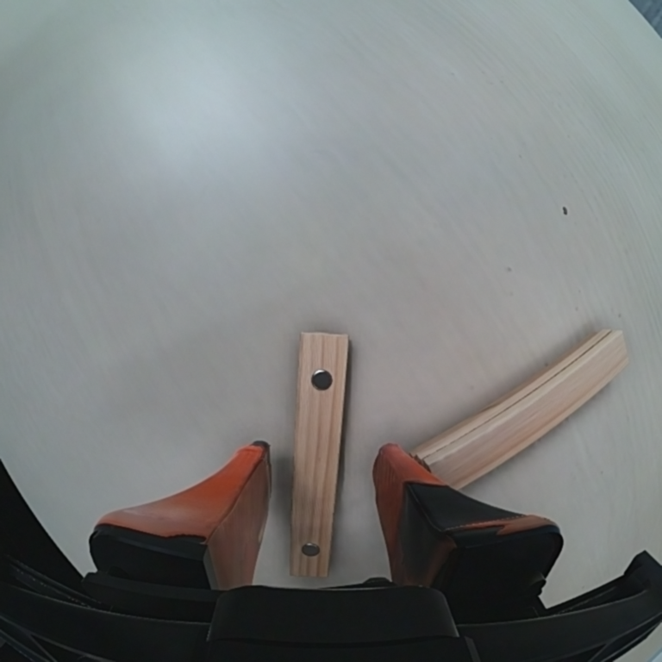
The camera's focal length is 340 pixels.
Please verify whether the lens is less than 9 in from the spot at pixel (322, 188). Yes.
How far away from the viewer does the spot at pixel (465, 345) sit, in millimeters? 126 mm.
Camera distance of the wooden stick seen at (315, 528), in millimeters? 119 mm.
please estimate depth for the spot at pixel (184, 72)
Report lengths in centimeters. 11.7 cm.
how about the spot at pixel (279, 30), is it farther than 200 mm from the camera No.
